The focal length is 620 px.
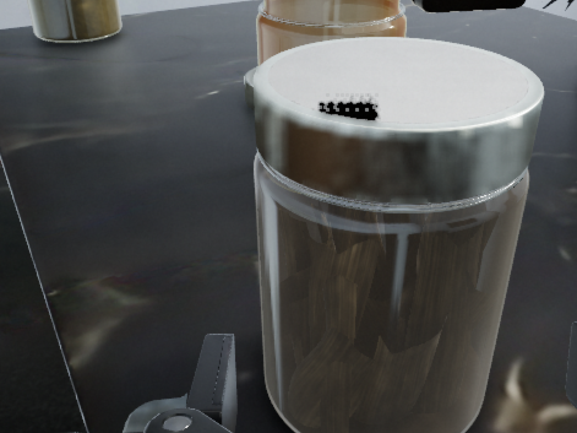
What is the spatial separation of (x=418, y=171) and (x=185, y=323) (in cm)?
14.8

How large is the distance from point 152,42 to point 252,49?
0.344 ft

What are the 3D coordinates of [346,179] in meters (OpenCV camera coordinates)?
(0.014, -0.009, 0.147)

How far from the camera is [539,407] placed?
21.6 cm

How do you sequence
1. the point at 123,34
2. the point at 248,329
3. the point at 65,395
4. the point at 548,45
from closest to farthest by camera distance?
the point at 248,329 < the point at 548,45 < the point at 123,34 < the point at 65,395

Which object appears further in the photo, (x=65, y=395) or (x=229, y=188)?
(x=65, y=395)

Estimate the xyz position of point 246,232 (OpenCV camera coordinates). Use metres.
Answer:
(-0.021, 0.008, 0.319)

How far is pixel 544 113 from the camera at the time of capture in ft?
1.485

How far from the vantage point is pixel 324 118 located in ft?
0.471

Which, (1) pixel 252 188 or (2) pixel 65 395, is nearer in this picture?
(1) pixel 252 188

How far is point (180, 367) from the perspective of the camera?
0.237 m

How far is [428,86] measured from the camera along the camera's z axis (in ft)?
0.529

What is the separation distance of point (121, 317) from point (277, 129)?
5.61 inches

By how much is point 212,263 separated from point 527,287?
145mm

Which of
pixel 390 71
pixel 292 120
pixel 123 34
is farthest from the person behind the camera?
pixel 123 34

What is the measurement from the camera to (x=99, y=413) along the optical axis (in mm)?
218

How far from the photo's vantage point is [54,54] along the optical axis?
0.592 meters

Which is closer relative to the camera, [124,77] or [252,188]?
[252,188]

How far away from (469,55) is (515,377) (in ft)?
0.395

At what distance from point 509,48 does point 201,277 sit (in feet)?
1.453

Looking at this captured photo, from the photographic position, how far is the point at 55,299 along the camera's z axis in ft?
0.900

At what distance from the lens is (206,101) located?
48.2cm

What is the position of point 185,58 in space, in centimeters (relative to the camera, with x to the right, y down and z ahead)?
(-9.5, -14.5, 57.9)
